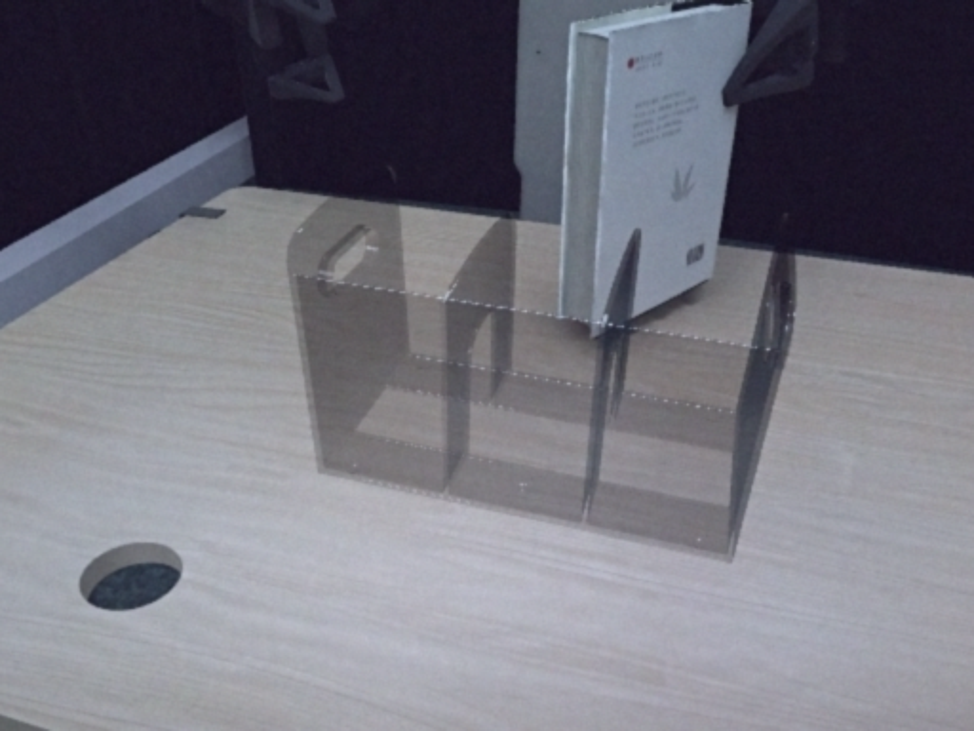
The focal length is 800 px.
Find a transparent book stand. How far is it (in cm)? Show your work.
Pixel: (472, 440)
Endpoints: (297, 333), (777, 390)
Span in the image = sqrt((777 - 297)^2 + (390 - 333)^2) = 483 px
Actual span ≈ 23.8 cm
Depth = focal length * actual span / span in the image = 800 * 23.8 / 483 = 39.4 cm
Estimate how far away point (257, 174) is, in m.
2.069
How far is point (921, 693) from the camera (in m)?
0.353
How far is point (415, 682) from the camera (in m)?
0.353
